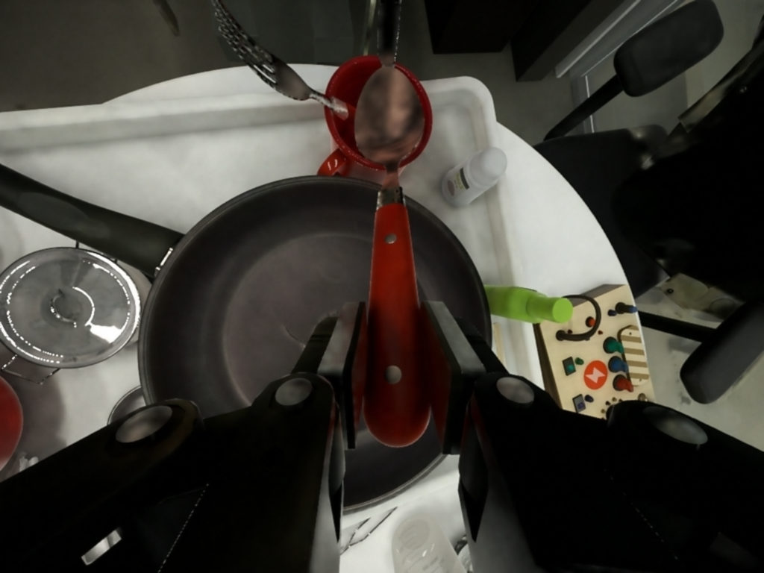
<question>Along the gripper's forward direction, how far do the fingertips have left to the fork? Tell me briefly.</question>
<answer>About 12.3 cm.</answer>
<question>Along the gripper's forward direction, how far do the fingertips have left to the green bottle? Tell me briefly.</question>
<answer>About 13.1 cm.</answer>
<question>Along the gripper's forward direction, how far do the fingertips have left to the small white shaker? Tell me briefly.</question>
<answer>About 18.2 cm.</answer>
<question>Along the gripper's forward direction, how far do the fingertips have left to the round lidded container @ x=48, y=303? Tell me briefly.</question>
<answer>About 10.5 cm.</answer>
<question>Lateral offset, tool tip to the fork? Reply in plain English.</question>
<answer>6.7 cm to the left to line up with the fork.</answer>
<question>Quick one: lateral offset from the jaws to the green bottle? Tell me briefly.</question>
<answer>12.4 cm to the right, more or less.</answer>
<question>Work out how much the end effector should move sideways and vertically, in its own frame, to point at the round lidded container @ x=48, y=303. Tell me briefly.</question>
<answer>Shift 27.0 cm to the left and 3.6 cm down.</answer>
